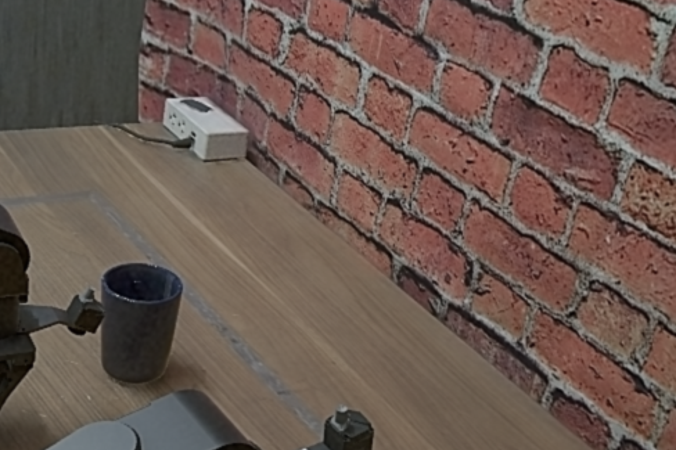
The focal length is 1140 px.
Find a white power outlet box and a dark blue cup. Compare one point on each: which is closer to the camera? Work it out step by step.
White power outlet box: pixel (211, 135), depth ≈ 166.7 cm
Dark blue cup: pixel (146, 299), depth ≈ 119.8 cm
Compare the depths: 119.8 < 166.7
Closer to the camera: dark blue cup
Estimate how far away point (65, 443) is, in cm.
63.7
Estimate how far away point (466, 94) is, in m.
1.318
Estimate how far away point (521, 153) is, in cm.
126.0
